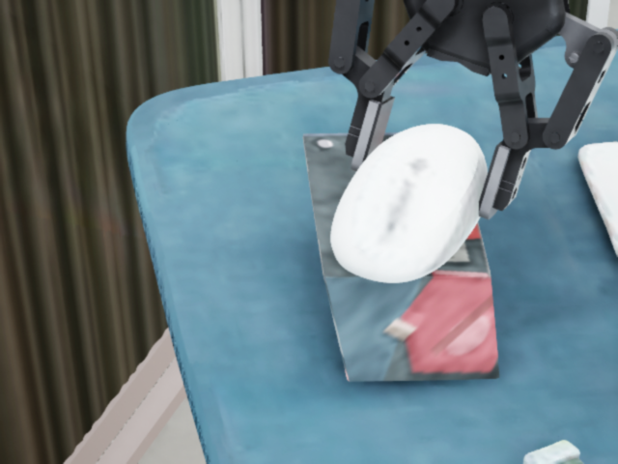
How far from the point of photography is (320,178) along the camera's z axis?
94.0 cm

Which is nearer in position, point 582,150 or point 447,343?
point 447,343

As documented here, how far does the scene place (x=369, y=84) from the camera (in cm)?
88.5

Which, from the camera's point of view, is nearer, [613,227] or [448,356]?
[448,356]

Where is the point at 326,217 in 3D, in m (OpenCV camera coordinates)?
(0.009, -0.007, 0.917)

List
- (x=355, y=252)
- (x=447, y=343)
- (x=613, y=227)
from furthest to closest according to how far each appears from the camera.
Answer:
(x=613, y=227)
(x=447, y=343)
(x=355, y=252)

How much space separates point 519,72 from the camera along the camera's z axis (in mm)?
884

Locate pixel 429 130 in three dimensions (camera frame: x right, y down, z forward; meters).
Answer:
(0.059, -0.049, 0.895)

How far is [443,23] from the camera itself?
2.848 feet

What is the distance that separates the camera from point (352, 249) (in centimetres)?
85.6

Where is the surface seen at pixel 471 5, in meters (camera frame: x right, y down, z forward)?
(0.077, -0.107, 0.861)

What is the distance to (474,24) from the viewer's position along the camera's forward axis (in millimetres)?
863

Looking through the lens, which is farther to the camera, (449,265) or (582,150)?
(582,150)

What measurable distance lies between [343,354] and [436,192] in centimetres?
10.4

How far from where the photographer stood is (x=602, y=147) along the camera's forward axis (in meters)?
1.06

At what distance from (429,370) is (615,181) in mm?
188

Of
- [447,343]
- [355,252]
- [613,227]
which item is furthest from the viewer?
[613,227]

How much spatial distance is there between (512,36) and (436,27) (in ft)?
0.12

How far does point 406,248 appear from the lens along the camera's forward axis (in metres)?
0.85

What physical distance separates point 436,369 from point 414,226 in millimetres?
101

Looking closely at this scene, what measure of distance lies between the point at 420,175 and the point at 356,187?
31mm

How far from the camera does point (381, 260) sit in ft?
2.79

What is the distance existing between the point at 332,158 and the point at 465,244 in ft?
0.31
